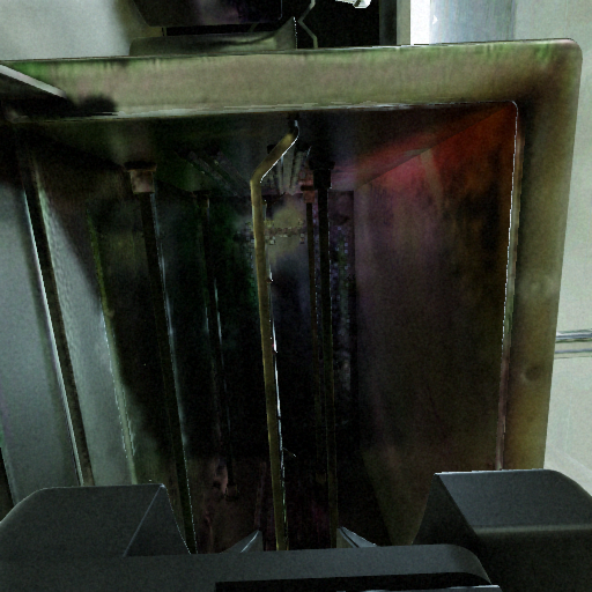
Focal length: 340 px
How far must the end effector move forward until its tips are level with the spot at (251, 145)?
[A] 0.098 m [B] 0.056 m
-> B
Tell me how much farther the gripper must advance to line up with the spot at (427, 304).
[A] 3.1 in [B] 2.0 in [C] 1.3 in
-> A
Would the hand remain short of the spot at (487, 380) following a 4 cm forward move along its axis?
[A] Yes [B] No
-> B
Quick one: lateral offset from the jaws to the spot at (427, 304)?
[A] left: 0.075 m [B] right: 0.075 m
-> B
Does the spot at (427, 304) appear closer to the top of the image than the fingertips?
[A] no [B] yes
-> B
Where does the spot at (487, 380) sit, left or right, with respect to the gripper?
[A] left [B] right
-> B
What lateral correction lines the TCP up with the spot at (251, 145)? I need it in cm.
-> left: 2.0 cm
